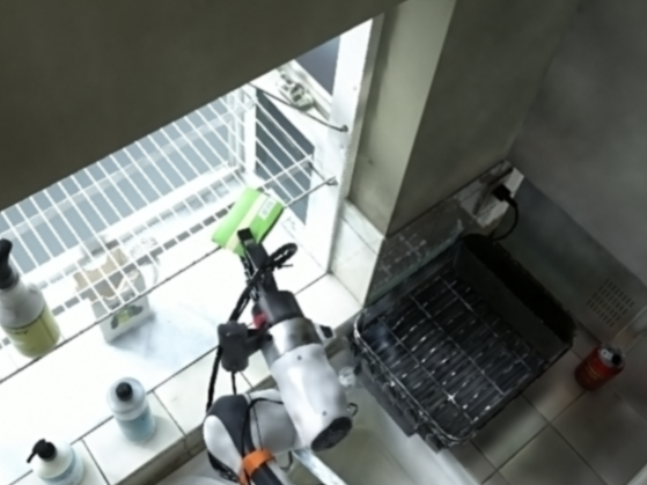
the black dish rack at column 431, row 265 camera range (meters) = 1.61
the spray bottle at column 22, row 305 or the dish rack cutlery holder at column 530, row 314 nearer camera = spray bottle
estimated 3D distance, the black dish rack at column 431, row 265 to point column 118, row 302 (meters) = 0.65
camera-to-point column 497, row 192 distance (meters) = 1.51
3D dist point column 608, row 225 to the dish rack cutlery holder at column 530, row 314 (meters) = 0.28
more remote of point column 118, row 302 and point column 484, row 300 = point column 484, row 300
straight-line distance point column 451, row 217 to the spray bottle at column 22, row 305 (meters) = 0.83
